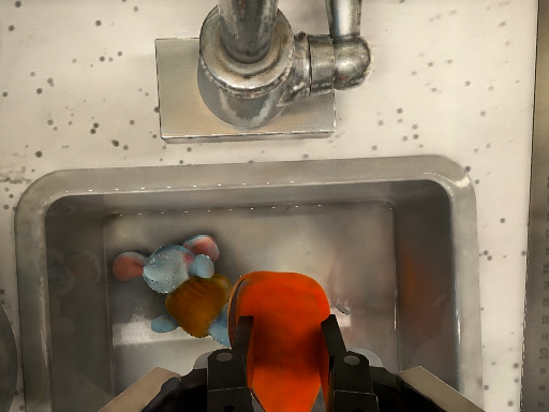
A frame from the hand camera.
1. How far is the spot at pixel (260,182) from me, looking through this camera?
22.7 cm
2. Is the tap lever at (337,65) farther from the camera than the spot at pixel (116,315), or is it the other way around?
the spot at pixel (116,315)
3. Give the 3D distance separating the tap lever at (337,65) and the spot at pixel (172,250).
15.6 cm
